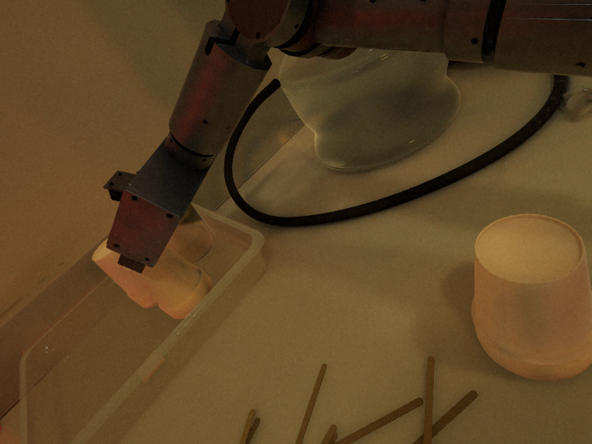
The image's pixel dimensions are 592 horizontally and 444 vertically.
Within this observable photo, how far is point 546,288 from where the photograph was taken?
6.58 inches

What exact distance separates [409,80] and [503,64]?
0.254 meters

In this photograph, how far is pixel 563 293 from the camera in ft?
0.554

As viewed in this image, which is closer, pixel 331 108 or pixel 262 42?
pixel 262 42

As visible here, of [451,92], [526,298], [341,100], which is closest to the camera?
[526,298]

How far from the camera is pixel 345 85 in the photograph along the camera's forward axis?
0.392 meters

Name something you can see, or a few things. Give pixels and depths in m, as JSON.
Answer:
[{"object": "loose tan wooden stick", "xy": [428, 423], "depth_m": 0.224}, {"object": "black hose", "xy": [328, 217], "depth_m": 0.422}, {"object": "clear plastic tray", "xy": [95, 359], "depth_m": 0.460}]

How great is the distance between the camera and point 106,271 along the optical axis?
1.465 ft

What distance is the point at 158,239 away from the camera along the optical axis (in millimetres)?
264

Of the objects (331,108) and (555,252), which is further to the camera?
(331,108)

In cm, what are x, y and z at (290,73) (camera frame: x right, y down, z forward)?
(-0.8, -20.0, 43.8)

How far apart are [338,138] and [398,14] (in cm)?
29.9

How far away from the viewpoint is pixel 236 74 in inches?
8.34

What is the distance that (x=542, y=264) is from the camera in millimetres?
175

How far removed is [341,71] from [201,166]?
0.214 meters

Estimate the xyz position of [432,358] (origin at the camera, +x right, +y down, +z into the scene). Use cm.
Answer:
(10.6, 10.6, 25.1)

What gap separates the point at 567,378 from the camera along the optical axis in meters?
0.210

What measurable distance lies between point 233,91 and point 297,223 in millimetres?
248
